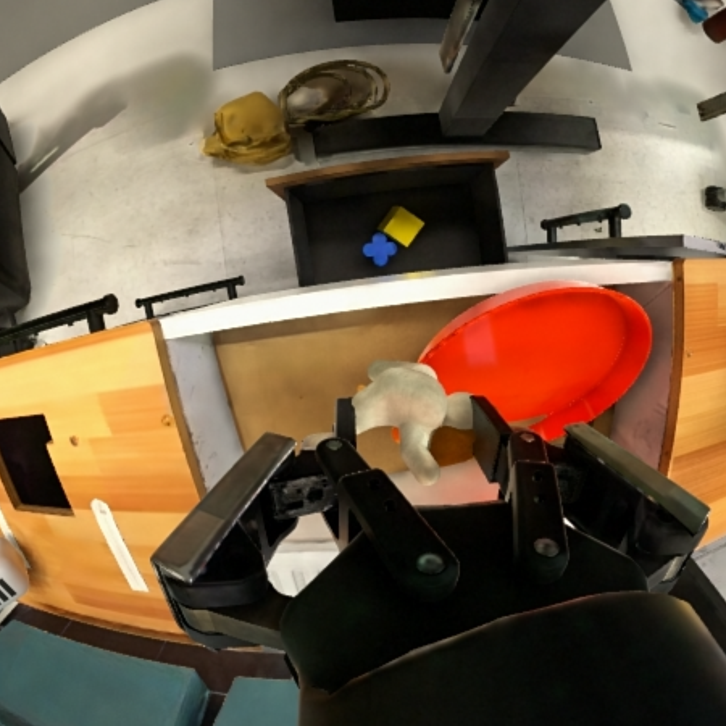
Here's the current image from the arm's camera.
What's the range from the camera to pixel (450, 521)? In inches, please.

3.5 inches.

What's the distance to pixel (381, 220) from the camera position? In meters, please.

0.529 meters.

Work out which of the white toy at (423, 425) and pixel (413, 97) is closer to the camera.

The white toy at (423, 425).

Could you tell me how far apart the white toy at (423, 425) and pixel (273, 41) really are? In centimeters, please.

87.4 centimeters.

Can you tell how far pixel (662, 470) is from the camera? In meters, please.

0.230 meters.

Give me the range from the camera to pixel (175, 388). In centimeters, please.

22.4 centimeters.

